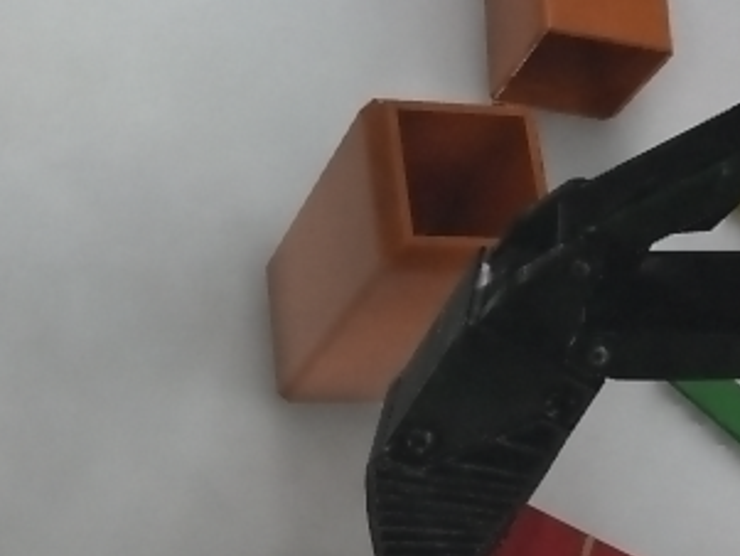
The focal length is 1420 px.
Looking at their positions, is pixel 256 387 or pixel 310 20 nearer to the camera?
pixel 256 387

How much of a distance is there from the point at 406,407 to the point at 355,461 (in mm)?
138

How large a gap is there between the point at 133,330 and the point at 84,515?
0.051 m

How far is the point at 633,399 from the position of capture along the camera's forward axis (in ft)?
1.331

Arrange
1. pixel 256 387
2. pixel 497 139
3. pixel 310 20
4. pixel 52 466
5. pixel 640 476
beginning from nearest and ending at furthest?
1. pixel 497 139
2. pixel 52 466
3. pixel 256 387
4. pixel 640 476
5. pixel 310 20

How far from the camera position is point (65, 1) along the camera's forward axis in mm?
400

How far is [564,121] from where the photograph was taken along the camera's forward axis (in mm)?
437

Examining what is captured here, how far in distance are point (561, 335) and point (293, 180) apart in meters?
0.188

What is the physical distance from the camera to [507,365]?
0.227 m

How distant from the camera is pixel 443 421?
234 mm

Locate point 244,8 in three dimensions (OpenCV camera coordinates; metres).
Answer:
(-0.037, -0.080, 0.418)

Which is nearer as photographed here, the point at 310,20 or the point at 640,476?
the point at 640,476

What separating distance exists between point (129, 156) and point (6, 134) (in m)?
0.033

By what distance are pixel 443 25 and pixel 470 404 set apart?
8.99 inches

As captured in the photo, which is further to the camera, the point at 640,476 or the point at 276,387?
the point at 640,476

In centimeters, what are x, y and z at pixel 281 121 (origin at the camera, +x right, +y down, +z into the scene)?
(-2.6, -4.5, 40.6)

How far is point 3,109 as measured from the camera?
0.381 meters

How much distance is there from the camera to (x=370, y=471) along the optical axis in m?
0.243

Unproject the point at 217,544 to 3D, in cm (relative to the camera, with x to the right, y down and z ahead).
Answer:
(-3.8, 6.7, 35.2)

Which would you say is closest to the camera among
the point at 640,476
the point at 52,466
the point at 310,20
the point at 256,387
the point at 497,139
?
the point at 497,139

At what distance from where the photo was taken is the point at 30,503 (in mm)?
342

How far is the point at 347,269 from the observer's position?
0.317 m

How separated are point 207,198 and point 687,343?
0.196 metres
